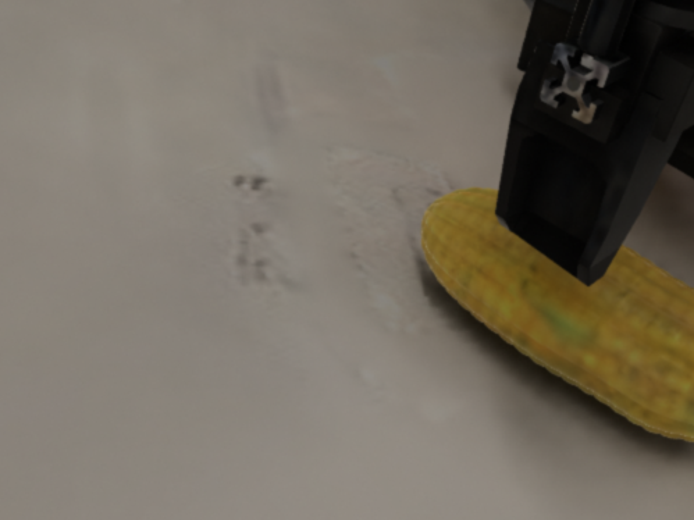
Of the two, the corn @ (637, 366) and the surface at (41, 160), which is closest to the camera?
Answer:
The corn @ (637, 366).
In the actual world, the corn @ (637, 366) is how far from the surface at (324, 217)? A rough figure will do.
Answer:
~10 centimetres.
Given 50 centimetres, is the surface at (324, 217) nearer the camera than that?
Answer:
Yes.
